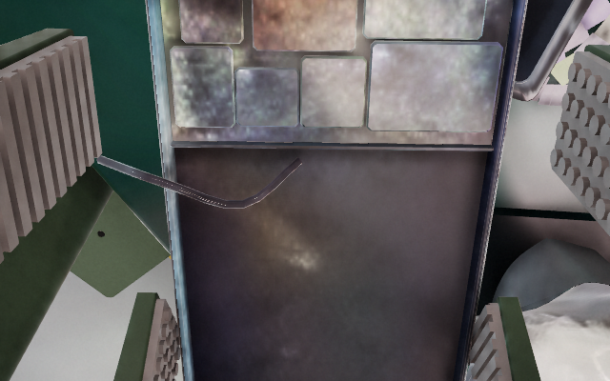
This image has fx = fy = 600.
distant one of the surface at (x=37, y=304), the surface at (x=500, y=356)	The surface at (x=37, y=304).
the surface at (x=586, y=100) camera range	3.8 inches.
closer: the surface at (x=113, y=346) or the surface at (x=63, y=266)	The surface at (x=63, y=266).
depth reading for the surface at (x=243, y=174)	5.4 inches.
the surface at (x=315, y=260) depth value	5.8 inches.
line length the surface at (x=63, y=266) to the surface at (x=37, y=304)	1.6 inches.
distance between the surface at (x=500, y=356) and the surface at (x=243, y=174)	2.8 inches.
